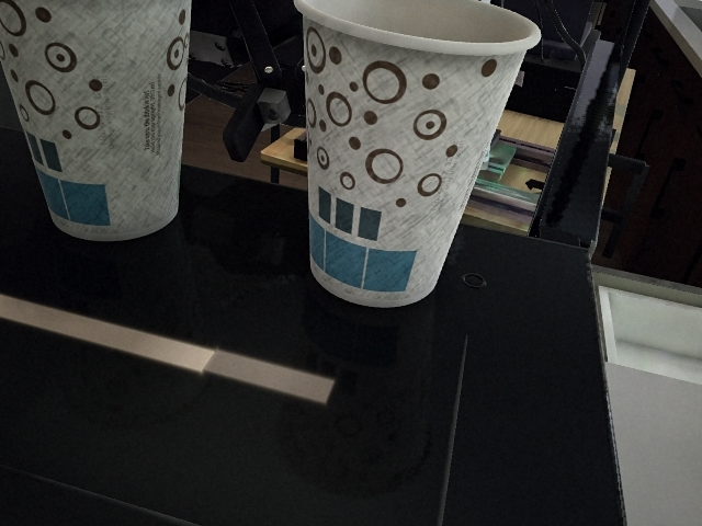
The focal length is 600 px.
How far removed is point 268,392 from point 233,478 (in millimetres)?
36

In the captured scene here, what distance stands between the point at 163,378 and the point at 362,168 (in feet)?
0.34

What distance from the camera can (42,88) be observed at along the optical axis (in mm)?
230

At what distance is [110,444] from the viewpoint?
0.19 meters

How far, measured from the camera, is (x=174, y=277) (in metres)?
0.26

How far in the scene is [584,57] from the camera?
1.00 metres

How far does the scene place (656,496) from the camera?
552 mm

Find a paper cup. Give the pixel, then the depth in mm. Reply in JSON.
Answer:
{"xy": [383, 167], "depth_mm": 213}

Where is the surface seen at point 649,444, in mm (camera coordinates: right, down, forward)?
(299, 181, 602)

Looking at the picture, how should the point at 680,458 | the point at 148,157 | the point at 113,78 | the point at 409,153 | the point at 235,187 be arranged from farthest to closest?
the point at 680,458
the point at 235,187
the point at 148,157
the point at 113,78
the point at 409,153

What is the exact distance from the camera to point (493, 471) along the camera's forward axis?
0.19m

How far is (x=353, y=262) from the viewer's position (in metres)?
0.24

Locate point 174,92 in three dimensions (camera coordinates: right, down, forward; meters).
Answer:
(-0.075, -0.073, 0.257)

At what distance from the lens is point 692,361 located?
0.95 meters

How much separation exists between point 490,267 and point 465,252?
1.6cm

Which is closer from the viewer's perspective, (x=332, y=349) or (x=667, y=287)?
(x=332, y=349)

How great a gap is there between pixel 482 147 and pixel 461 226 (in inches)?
4.06

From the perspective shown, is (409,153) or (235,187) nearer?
(409,153)
